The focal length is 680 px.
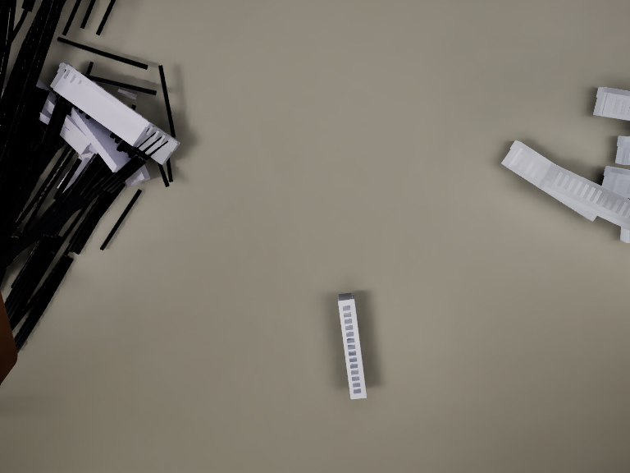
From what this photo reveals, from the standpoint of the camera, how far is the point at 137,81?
0.621 feet

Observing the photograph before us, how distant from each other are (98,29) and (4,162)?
4.4 centimetres

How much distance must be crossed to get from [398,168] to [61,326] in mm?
112

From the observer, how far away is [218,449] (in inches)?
8.44

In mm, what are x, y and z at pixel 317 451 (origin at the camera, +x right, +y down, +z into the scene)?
(1, 68, 214)

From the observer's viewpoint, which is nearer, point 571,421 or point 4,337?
point 4,337

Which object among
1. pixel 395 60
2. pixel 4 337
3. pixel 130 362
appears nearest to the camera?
pixel 4 337

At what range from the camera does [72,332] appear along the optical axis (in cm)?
20.7

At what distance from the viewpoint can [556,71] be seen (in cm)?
18.6

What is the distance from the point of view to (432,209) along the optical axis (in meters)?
0.195

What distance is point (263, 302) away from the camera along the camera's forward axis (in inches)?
7.99

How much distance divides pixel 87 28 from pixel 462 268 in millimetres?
126

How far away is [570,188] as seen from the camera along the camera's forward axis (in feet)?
0.602

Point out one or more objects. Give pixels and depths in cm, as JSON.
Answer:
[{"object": "white connector", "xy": [356, 376], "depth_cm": 20.2}]

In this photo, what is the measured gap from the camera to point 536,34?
0.184 m

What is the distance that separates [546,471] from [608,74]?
4.81 inches

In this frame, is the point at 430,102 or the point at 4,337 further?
the point at 430,102

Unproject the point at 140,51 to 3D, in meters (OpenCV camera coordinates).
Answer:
(-0.048, -0.051, 0.188)
